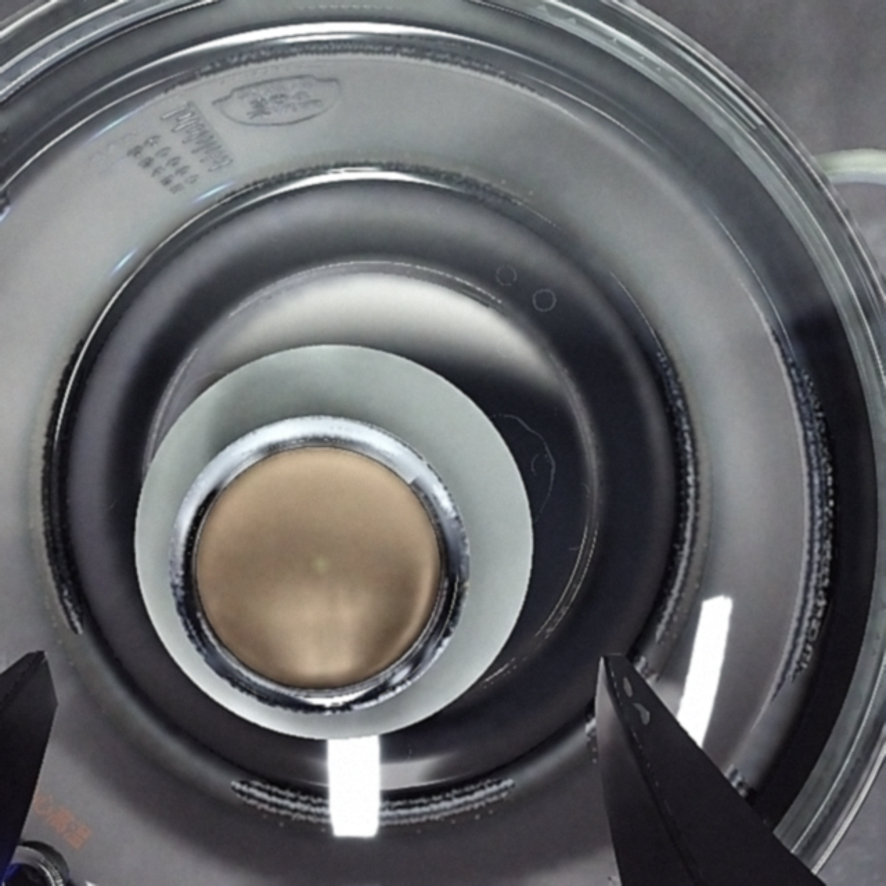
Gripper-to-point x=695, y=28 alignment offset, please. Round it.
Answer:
About 10 cm to the right and 5 cm up.
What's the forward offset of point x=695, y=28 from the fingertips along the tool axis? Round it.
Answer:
Point x=695, y=28 is 25 cm ahead.
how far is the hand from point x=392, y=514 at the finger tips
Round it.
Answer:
My estimate: 3 cm.
